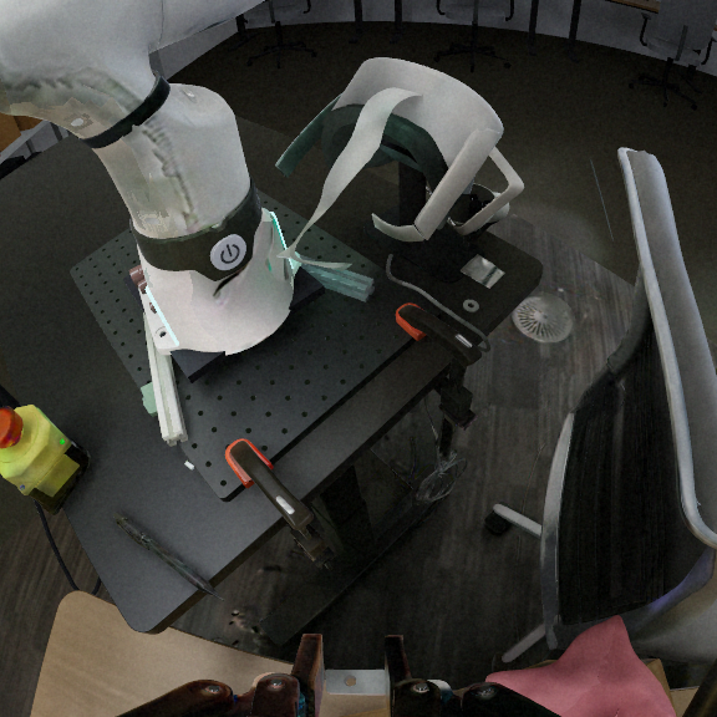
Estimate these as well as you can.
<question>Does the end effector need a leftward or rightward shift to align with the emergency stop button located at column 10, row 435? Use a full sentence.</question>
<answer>Aligning the TCP with the emergency stop button requires a shift to the left.</answer>
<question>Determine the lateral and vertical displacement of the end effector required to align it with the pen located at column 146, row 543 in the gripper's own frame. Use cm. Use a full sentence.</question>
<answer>It's 20.2 cm left and 2.5 cm down in the gripper's frame.</answer>
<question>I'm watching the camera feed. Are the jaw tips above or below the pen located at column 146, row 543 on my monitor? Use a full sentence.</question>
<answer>In the shot, the jaw tips are below the pen located at column 146, row 543.</answer>
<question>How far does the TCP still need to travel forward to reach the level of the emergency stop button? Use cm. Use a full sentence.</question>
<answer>Along where the gripper points, the separation between its tips and the emergency stop button is 18.0 cm.</answer>
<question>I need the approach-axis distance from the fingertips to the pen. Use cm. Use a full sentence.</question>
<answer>The forward offset of the pen from the gripper's fingertips along the gripper's axis is 22.0 cm.</answer>
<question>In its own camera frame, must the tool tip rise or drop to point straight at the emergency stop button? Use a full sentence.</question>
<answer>In the gripper's camera frame, the direction toward the emergency stop button is up.</answer>
